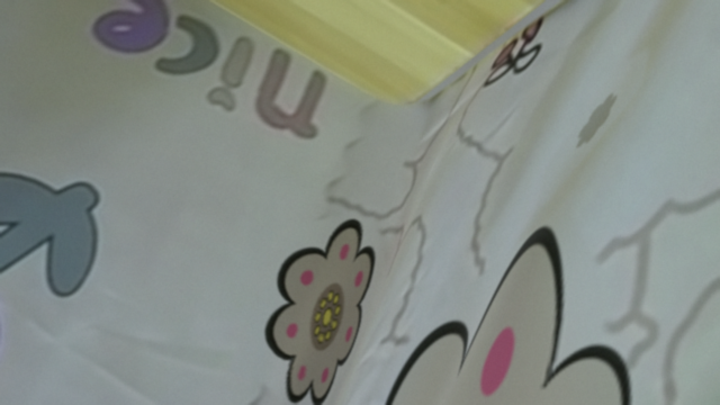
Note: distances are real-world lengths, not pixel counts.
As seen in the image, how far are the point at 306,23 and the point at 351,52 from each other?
0.043 m

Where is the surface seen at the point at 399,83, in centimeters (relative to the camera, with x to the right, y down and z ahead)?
(3.3, -9.8, 67.4)

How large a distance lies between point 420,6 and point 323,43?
0.382 feet

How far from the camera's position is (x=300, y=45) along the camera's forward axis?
0.680 meters

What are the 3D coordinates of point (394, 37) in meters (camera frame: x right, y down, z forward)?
(0.026, -0.126, 0.619)

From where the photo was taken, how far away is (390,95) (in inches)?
27.38

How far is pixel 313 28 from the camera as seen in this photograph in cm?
65.1

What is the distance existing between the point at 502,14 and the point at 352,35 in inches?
5.36

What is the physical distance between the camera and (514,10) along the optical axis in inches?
21.23

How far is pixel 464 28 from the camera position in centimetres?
57.7

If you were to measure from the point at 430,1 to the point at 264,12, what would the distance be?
0.157 metres

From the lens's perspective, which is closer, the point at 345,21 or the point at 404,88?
the point at 345,21

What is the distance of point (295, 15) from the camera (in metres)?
0.644

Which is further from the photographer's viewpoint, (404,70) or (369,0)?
(404,70)

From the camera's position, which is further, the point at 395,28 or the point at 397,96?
the point at 397,96

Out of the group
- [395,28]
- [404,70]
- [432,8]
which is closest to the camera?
[432,8]

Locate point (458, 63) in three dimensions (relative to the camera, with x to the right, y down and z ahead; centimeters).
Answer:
(7.5, -10.5, 61.7)

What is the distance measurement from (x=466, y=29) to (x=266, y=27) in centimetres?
18.5

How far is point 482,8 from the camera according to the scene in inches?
21.65

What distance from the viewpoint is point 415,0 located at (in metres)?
0.570

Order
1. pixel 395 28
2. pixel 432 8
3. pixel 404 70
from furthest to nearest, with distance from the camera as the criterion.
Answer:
pixel 404 70 → pixel 395 28 → pixel 432 8

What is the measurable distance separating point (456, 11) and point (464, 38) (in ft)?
0.094

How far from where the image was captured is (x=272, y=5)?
643mm
